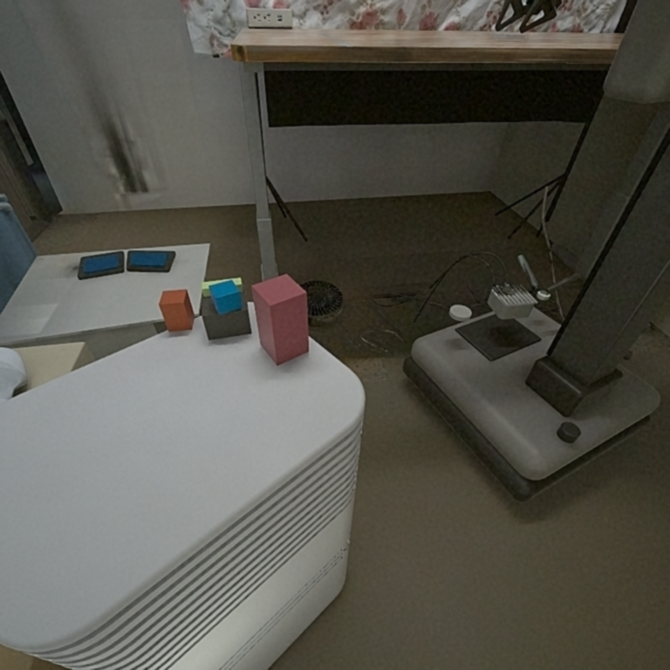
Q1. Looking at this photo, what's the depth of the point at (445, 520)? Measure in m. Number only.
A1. 0.9

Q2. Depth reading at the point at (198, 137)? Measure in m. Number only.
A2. 2.0

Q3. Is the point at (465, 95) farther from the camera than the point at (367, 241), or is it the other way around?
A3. point at (367, 241)

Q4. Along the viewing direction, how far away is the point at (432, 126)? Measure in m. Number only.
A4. 2.2

